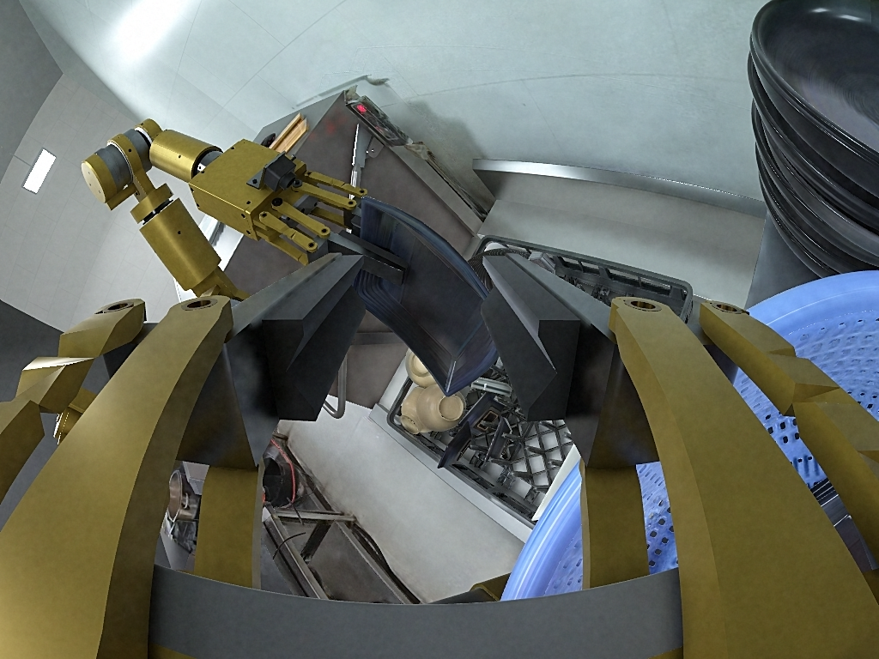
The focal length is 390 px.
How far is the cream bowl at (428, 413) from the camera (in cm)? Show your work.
Physical span ≈ 10.2 cm
Opposite edges: (416, 401), (463, 416)
Span in pixels = √((463 - 416)² + (416 - 401)²) = 49 px
Distance from the camera = focal length × physical span / span in pixels = 390 × 10.2 / 49 = 81.2 cm
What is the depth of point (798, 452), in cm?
18.3
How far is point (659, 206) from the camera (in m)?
0.64
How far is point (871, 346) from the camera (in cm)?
12.3
